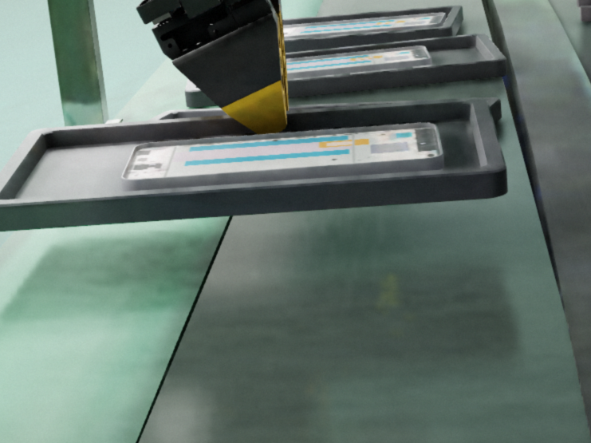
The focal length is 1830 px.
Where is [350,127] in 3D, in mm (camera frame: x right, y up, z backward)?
(31, 52, -1014)

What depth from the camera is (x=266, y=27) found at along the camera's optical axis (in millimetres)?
972

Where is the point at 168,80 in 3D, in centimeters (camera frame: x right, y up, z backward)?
(-10.8, 12.0, -155.8)

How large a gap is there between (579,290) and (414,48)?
72.5 cm

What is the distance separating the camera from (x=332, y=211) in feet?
3.369

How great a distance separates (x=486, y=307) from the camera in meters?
0.817

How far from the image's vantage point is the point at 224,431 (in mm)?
694

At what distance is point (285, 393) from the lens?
73.1cm

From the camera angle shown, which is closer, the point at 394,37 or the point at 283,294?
the point at 283,294

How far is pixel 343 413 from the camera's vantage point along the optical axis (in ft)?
2.297

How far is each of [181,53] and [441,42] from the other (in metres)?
0.582

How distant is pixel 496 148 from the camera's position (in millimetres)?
905

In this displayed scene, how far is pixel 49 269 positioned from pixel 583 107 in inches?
17.19

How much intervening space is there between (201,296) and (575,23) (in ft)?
2.767

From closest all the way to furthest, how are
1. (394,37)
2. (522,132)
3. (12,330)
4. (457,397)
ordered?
(457,397), (12,330), (522,132), (394,37)

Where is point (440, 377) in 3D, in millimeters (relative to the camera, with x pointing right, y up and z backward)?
(58, -62, -731)

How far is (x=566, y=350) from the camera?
74.8 centimetres

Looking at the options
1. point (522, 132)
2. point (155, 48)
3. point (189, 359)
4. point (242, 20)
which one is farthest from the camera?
point (155, 48)

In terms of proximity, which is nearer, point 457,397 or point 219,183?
point 457,397

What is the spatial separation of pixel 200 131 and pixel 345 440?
377 millimetres

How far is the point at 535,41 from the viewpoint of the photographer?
1.541m

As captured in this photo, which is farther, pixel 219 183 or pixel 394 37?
pixel 394 37

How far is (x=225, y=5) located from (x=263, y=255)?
5.41 inches
